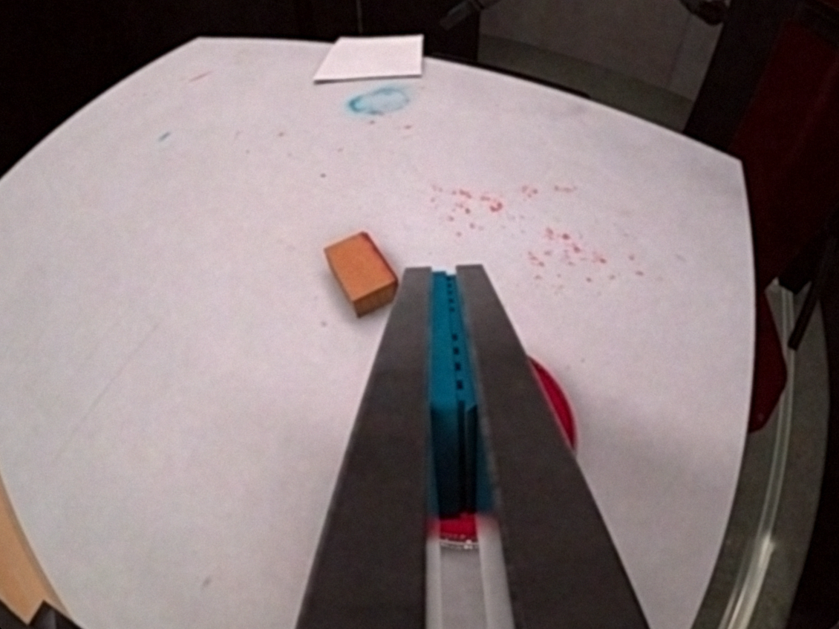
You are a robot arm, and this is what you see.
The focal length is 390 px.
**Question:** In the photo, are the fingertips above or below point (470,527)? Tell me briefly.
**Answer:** In the photo, the fingertips are above point (470,527).

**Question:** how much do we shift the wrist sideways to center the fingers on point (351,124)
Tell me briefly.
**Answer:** 66 mm left to line up with point (351,124).

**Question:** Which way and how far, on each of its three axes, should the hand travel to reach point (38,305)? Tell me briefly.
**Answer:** Looks like 287 mm left, 35 mm down and 80 mm forward.

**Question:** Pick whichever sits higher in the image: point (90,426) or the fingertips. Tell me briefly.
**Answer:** In the image, the fingertips appear higher than point (90,426).

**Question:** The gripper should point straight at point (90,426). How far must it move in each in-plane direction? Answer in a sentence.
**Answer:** The offset is 177 mm left and 75 mm down.

